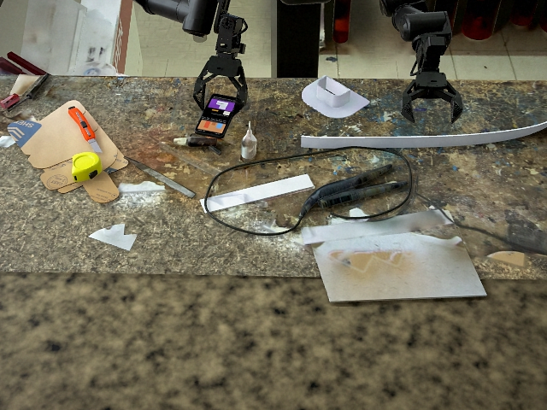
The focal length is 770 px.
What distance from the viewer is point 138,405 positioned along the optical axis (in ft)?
5.20

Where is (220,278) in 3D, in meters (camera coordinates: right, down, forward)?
(-0.124, 0.174, 1.809)

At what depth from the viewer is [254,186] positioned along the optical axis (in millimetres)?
2006

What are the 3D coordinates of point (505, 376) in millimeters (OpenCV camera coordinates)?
(491, 363, 1627)

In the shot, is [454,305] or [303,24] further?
[303,24]

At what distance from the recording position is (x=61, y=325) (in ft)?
5.65

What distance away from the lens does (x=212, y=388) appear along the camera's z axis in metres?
1.61

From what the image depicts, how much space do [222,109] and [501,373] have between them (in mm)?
996

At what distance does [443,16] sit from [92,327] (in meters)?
1.23

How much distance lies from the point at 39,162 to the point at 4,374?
0.65 m

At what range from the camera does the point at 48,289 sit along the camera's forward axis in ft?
5.88

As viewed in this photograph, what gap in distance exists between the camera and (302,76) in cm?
273.1

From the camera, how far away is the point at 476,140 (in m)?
2.11

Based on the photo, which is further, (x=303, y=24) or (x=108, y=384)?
(x=303, y=24)

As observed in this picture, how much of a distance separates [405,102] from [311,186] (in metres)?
0.33

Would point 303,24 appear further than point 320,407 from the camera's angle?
Yes

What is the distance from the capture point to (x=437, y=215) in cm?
193.4
